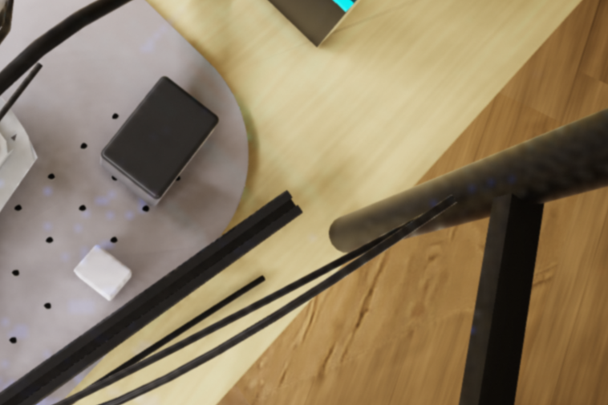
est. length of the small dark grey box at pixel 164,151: 10 cm
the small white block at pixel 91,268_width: 4 cm
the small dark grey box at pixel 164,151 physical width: 7 cm
